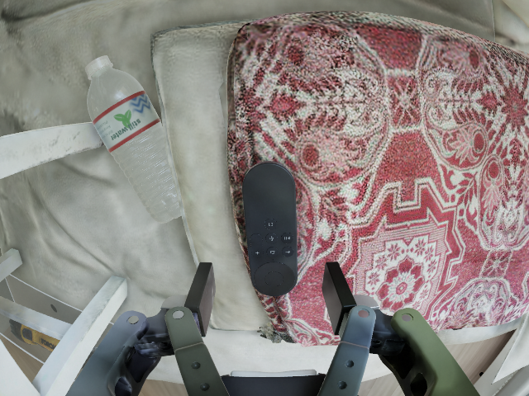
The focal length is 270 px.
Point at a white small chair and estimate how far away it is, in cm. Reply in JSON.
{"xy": [45, 384], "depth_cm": 15.6}
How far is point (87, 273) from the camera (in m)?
0.347
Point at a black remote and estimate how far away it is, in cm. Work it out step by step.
Location: (274, 185)
Edge pixels: (245, 229), (296, 227)
Size in the image = √((296 - 245)² + (229 - 227)²) = 51 px
True size ≈ 3.8 cm
Depth = focal length · true size / size in the image = 270 · 3.8 / 51 = 20.1 cm
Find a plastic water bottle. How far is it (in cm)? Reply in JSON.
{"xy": [134, 124], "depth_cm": 23.0}
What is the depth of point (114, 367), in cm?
7.1
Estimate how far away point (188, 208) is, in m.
0.252
